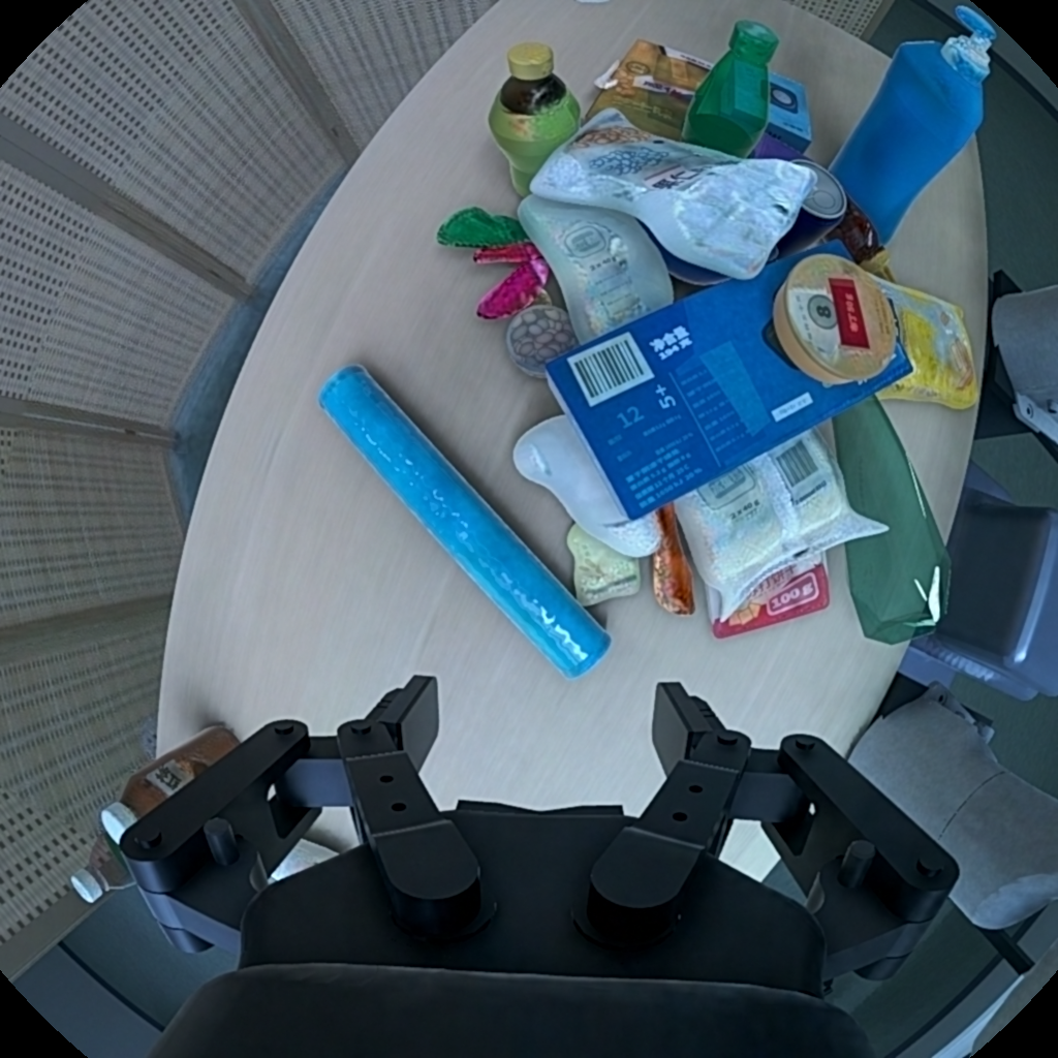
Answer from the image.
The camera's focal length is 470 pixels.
Prompt: Could you estimate how far the blue box located at (x=682, y=426) is from the camera?
[a] 13.1 cm
[b] 48.3 cm
[c] 25.1 cm
[d] 6.8 cm
Response: c

Prompt: Could you estimate how far the blue pump bottle located at (x=866, y=165) is from the camera?
[a] 48.3 cm
[b] 25.5 cm
Response: b

Prompt: Could you estimate how far the green bottle located at (x=533, y=136) is from the camera?
[a] 24.9 cm
[b] 38.5 cm
Response: a

Prompt: Could you estimate how far the blue tube is from the camera?
[a] 32.5 cm
[b] 67.7 cm
[c] 140.7 cm
Response: a

